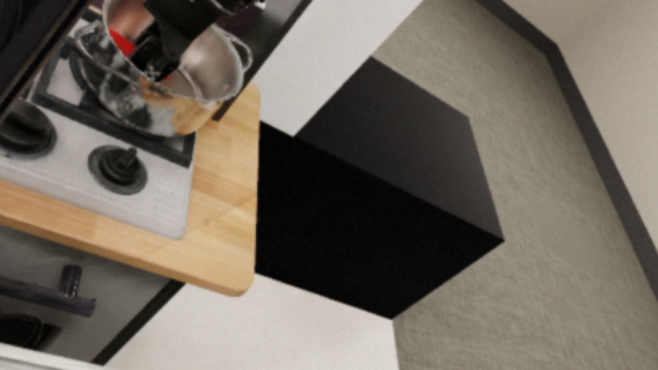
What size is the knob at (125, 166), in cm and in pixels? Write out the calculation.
True span: about 3.1 cm
Opposite edges: (100, 168), (140, 165)
Apparent span = sqrt((140 - 100)^2 + (168 - 165)^2) = 40 px
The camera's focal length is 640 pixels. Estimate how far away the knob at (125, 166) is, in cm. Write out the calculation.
Distance from the camera = focal length * true span / apparent span = 640 * 3.1 / 40 = 49.6 cm
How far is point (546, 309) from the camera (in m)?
2.221
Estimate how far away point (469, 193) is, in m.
1.394
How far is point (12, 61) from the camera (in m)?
0.206
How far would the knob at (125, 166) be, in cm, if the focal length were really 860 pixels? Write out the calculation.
Distance from the camera = focal length * true span / apparent span = 860 * 3.1 / 40 = 66.7 cm
